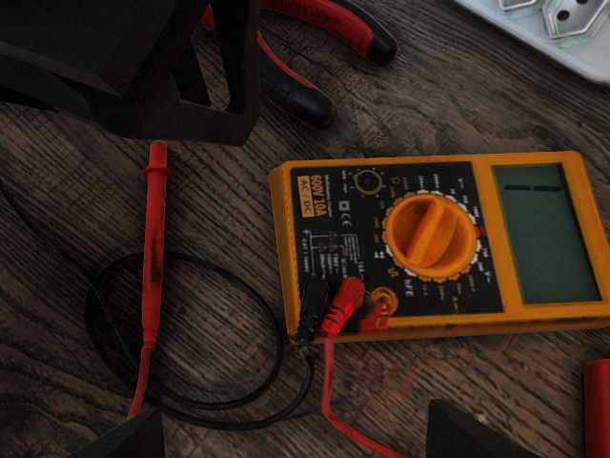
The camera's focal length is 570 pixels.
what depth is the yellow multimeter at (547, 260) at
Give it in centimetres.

21.9 centimetres

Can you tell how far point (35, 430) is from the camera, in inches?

8.3 inches

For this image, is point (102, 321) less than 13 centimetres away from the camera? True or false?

false

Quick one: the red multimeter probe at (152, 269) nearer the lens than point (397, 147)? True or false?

true

